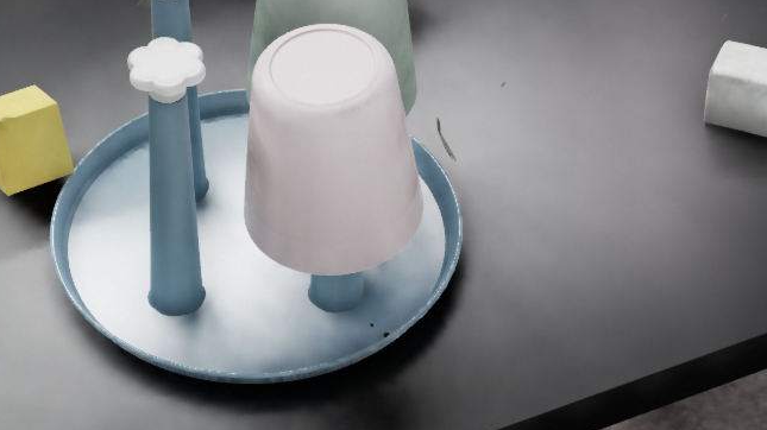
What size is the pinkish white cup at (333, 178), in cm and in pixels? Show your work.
True size ~ 10.3 cm
Endpoints: (333, 23), (333, 275)
Size in the image = 275 - 23 = 252 px
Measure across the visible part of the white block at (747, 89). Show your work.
True size ~ 3.9 cm
Endpoints: (738, 130), (758, 47)
Size in the image = sqrt((758 - 738)**2 + (130 - 47)**2) = 85 px
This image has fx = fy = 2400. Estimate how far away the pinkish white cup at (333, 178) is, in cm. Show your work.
Distance = focal length * true size / size in the image = 2400 * 10.3 / 252 = 98.1 cm
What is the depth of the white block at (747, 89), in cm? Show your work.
Distance = focal length * true size / size in the image = 2400 * 3.9 / 85 = 110.1 cm
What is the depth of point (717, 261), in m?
1.055
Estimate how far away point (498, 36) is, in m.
1.166
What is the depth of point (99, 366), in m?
1.030
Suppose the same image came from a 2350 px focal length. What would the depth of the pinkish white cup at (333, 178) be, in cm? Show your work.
Distance = focal length * true size / size in the image = 2350 * 10.3 / 252 = 96.1 cm
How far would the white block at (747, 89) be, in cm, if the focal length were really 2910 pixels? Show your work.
Distance = focal length * true size / size in the image = 2910 * 3.9 / 85 = 133.5 cm
